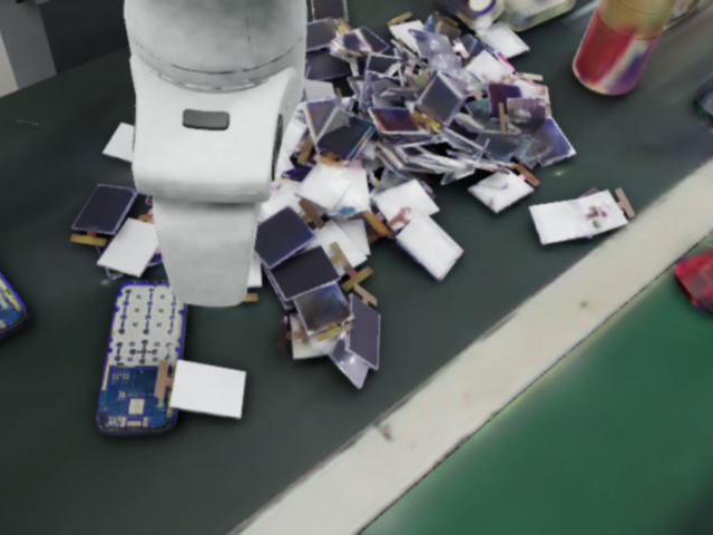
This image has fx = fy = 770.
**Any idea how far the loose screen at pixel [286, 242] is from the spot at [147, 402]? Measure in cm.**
15.2 centimetres

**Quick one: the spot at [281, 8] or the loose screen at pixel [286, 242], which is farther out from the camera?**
The loose screen at pixel [286, 242] is further away.

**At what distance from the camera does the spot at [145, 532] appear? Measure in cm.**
Looks like 46.1 centimetres.

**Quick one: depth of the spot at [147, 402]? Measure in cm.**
Looks like 49.8 centimetres.

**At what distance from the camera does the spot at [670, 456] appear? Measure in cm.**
That's 52.7 centimetres.

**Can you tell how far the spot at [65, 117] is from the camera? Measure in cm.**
It's roughly 64.2 centimetres from the lens.

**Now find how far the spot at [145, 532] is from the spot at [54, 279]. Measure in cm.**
19.7 centimetres

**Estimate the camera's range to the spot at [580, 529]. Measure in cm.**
About 49.1 centimetres.

